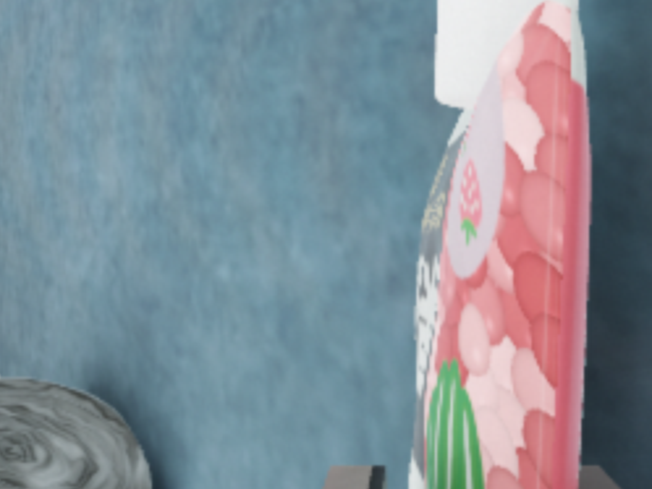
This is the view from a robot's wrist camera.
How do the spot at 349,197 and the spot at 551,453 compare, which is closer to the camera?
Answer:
The spot at 551,453
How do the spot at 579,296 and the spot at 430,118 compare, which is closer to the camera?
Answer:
The spot at 579,296
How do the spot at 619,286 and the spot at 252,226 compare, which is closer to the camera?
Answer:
The spot at 619,286
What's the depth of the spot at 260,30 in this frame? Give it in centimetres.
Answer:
22.6 cm
